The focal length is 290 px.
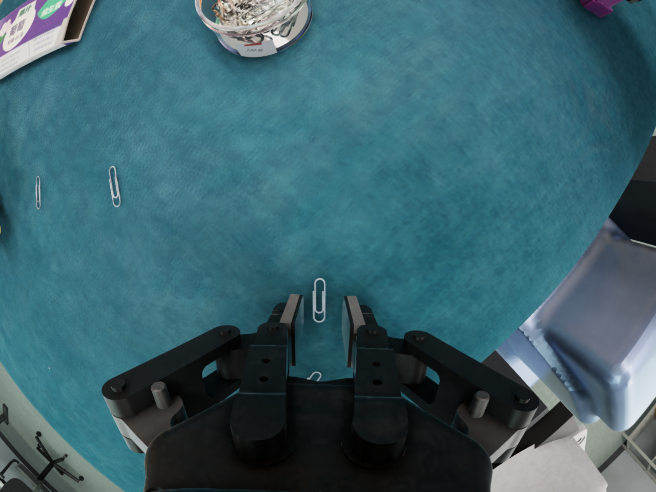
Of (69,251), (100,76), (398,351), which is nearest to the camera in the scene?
(398,351)

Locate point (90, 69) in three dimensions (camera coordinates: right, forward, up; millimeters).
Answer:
(-175, 132, 130)

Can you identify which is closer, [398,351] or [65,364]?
[398,351]

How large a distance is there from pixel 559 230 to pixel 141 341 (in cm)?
31.2

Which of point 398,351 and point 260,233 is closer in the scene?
point 398,351

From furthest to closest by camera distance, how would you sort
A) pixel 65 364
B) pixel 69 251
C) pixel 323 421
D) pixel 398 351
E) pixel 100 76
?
1. pixel 65 364
2. pixel 69 251
3. pixel 100 76
4. pixel 398 351
5. pixel 323 421

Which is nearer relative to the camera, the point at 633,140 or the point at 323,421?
the point at 323,421

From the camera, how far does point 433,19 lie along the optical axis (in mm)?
130

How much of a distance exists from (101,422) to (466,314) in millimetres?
363

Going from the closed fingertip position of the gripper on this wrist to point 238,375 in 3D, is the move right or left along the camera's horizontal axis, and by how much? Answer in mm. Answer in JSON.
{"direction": "left", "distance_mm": 33}

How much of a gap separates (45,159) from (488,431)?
312mm

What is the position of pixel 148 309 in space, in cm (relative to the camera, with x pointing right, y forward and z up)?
(-12.3, 16.8, -4.4)

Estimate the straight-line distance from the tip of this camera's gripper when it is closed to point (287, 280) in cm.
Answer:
3.1

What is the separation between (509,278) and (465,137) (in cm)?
9.5

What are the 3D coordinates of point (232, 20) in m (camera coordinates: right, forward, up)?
(-0.048, 0.108, 0.113)

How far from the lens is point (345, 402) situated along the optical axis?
0.070 m

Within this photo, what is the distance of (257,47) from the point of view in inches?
4.87

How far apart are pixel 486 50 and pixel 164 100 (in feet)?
0.668

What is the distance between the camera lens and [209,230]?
15.7 centimetres

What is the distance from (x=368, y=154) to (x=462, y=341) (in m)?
0.135

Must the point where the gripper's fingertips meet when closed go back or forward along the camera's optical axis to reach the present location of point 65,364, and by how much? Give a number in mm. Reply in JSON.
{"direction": "forward", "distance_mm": 35}

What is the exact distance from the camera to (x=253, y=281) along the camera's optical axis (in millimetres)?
163

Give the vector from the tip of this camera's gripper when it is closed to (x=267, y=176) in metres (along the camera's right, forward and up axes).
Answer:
(-0.030, 0.003, 0.075)

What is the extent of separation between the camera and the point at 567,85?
0.441 feet

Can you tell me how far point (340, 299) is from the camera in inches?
6.50

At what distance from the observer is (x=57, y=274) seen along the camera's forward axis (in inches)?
6.45

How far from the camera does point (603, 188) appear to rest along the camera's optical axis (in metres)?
0.149
